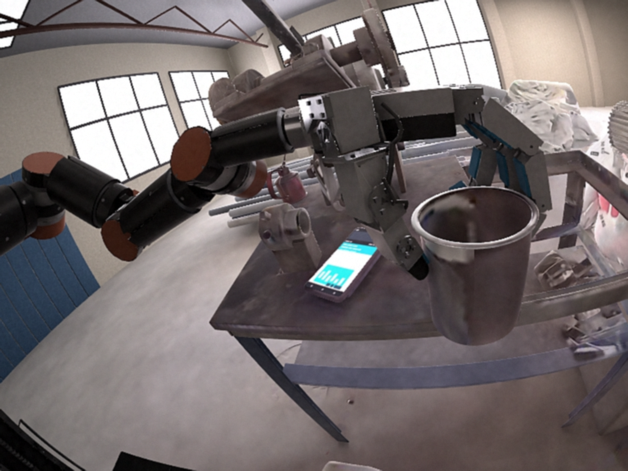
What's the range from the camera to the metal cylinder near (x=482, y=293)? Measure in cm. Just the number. 18
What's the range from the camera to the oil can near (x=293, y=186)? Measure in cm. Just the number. 77
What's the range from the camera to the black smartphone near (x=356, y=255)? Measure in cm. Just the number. 45
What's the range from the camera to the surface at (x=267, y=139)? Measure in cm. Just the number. 24
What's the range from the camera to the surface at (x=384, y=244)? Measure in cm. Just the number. 20
